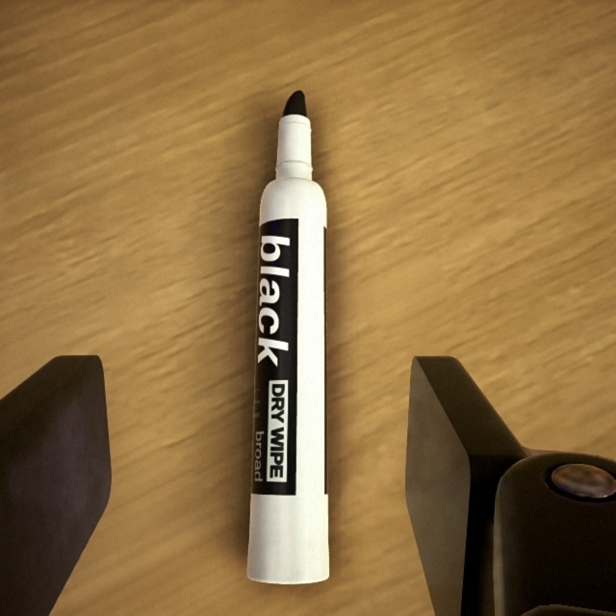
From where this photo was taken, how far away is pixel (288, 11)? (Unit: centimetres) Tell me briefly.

The depth is 19.2 cm.

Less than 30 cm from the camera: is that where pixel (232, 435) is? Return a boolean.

True

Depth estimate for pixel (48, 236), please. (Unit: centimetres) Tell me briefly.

Roughly 17.8 cm from the viewpoint.

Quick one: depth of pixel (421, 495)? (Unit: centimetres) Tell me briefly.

8.3 cm.

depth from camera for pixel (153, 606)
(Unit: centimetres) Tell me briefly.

I'd say 15.9 cm.

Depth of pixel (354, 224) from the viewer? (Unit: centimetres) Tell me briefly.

Pixel (354, 224) sits about 17.9 cm away.

